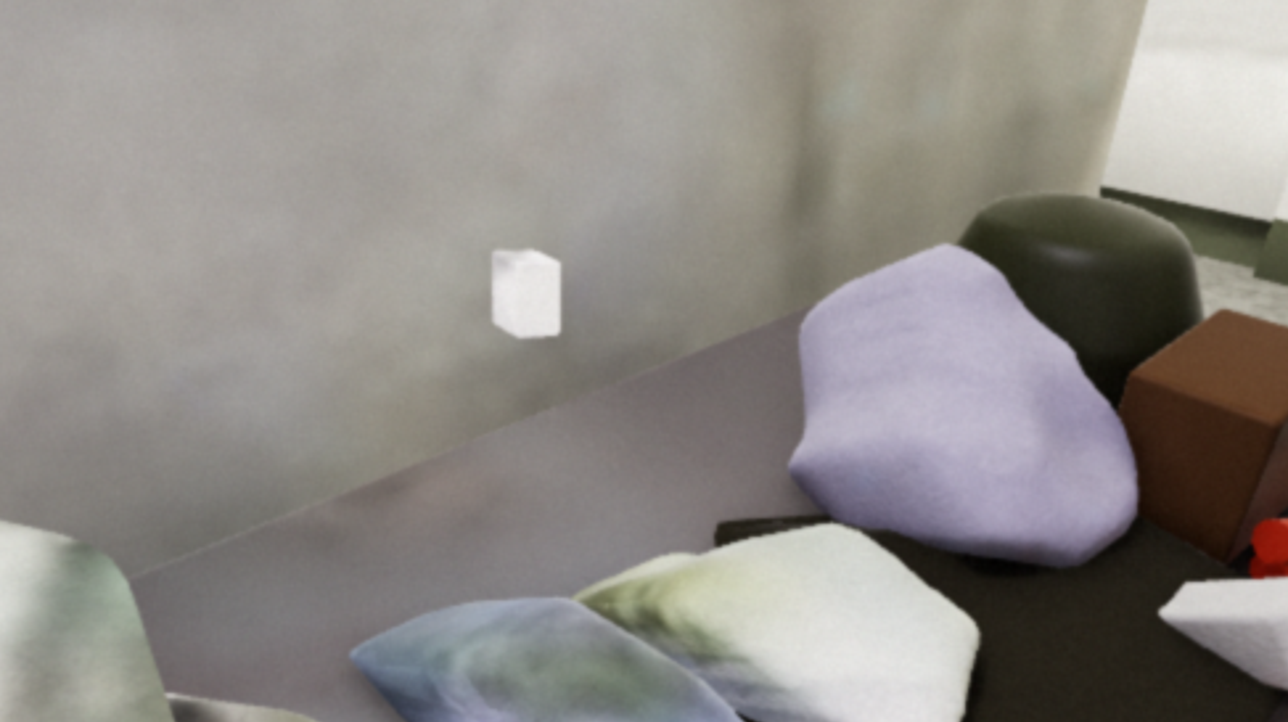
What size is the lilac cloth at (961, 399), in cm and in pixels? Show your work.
Physical span ≈ 13.7 cm
Edges: (801, 377), (1120, 422)
Span in the image = sqrt((1120 - 801)^2 + (422 - 377)^2) = 322 px
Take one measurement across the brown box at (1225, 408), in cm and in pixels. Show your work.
Physical span ≈ 10.4 cm
Edges: (1170, 534), (1265, 320)
Span in the image = sqrt((1265 - 1170)^2 + (534 - 320)^2) = 234 px
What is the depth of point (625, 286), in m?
0.541
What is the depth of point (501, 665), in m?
0.255
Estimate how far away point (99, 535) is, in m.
0.406
